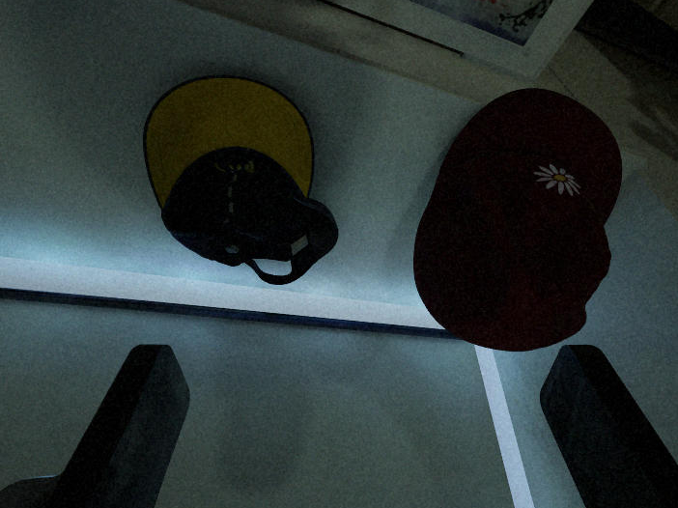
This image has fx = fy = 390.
Q: is the maroon cap at x=464, y=233 nearer to camera compared to the point at x=381, y=124
A: Yes
Q: is the point at x=415, y=139 nearer to camera compared to the point at x=571, y=377
A: No
Q: is the point at x=484, y=120 nearer to camera compared to the point at x=195, y=185
A: Yes
Q: is the point at x=302, y=201 nearer to camera compared to the point at x=134, y=437
A: No
Q: Estimate the real-world distance between the maroon cap at x=464, y=233 and the point at x=571, y=377. (Unit: mm) Reply in plain English.
A: The maroon cap at x=464, y=233 and the point at x=571, y=377 are 298 mm apart.
